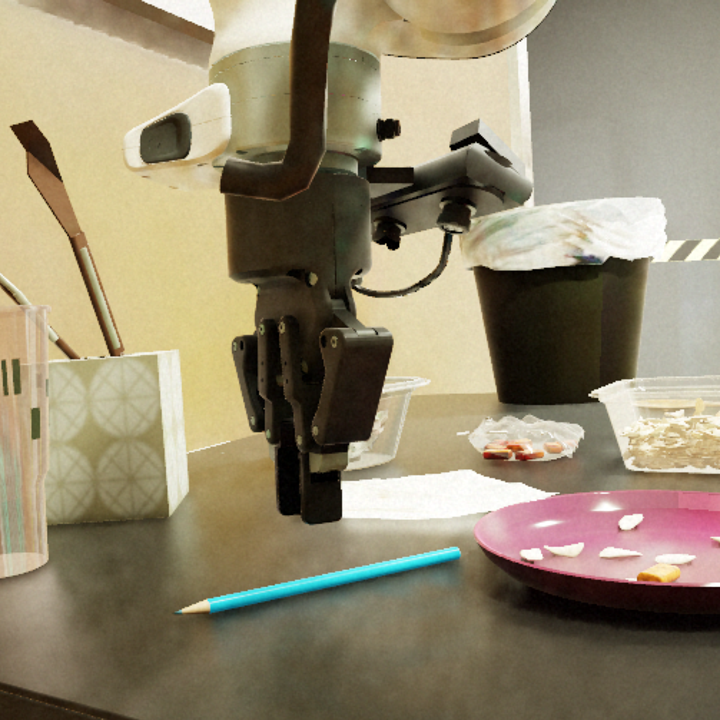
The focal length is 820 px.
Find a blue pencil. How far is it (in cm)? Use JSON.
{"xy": [195, 609], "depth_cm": 41.8}
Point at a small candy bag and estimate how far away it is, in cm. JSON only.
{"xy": [511, 435], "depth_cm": 74.9}
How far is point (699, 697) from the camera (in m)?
0.294
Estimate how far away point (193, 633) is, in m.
0.398
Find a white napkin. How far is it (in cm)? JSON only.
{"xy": [368, 498], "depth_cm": 65.1}
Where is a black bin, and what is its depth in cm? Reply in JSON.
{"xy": [567, 338], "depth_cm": 115.2}
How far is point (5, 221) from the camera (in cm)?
79.7
